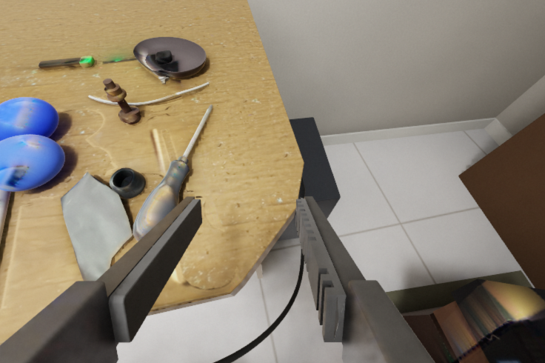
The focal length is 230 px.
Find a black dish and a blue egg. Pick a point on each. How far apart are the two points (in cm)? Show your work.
Black dish: at (185, 50), depth ≈ 29.3 cm
Blue egg: at (23, 153), depth ≈ 16.5 cm
Gap across the image ≈ 15.5 cm
Depth gap = 29.3 - 16.5 = 12.8 cm
Total distance = √(gap across the image² + depth gap²) = √(15.5² + 12.8²) = 20.1 cm
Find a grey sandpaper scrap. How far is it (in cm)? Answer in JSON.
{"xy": [102, 229], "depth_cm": 16.2}
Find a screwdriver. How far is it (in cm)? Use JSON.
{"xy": [148, 220], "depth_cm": 14.8}
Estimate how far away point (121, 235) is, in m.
0.16
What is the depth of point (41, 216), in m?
0.17
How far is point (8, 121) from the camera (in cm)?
18.4
